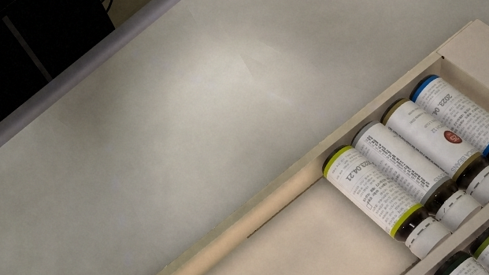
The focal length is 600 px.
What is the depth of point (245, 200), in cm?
37.9
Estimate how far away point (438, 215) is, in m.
0.330
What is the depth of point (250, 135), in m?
0.401
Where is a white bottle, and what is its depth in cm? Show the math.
Pixel: (401, 213)
Endpoints: (330, 153), (414, 227)
Apparent size = √((414 - 330)² + (227 - 153)²) = 112 px
Actual size ≈ 6.3 cm
Depth = focal length · actual size / apparent size = 600 · 6.3 / 112 = 33.8 cm
